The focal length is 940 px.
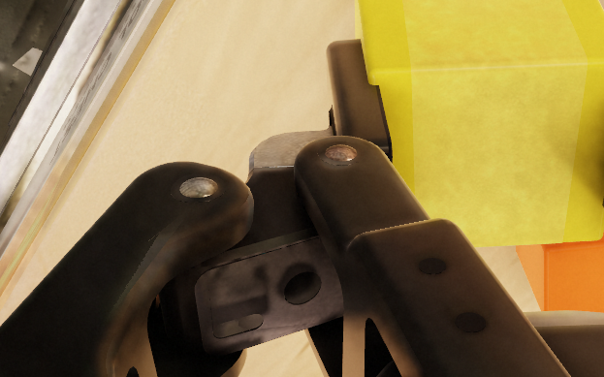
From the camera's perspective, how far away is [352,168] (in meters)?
0.114

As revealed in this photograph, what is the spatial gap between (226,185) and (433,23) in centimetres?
5.3

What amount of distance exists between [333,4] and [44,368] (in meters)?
0.130

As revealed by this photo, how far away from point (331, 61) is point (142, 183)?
4.9 centimetres

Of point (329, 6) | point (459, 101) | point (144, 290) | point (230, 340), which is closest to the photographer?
point (144, 290)

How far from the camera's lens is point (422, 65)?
139 mm

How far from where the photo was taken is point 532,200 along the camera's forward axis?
5.93 inches

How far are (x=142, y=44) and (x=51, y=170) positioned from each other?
0.047 metres

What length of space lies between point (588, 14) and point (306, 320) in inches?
2.69

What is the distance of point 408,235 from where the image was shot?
0.095 meters

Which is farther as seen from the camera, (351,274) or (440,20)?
(440,20)

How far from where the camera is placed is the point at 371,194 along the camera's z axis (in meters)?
0.109

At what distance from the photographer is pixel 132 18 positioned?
233mm

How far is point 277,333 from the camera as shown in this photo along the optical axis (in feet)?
0.397

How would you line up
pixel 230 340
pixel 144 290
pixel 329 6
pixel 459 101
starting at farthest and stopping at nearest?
pixel 329 6 → pixel 459 101 → pixel 230 340 → pixel 144 290

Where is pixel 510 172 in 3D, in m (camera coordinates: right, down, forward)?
(0.033, -0.002, 0.148)

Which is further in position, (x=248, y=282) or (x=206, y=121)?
(x=206, y=121)

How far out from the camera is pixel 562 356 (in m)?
0.089

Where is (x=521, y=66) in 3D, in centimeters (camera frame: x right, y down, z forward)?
(3.2, -1.8, 13.9)

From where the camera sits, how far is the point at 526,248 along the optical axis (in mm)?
217

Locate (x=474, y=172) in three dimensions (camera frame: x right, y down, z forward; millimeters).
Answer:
(27, -3, 148)

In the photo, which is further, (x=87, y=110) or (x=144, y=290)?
(x=87, y=110)

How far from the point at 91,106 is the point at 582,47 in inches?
4.96
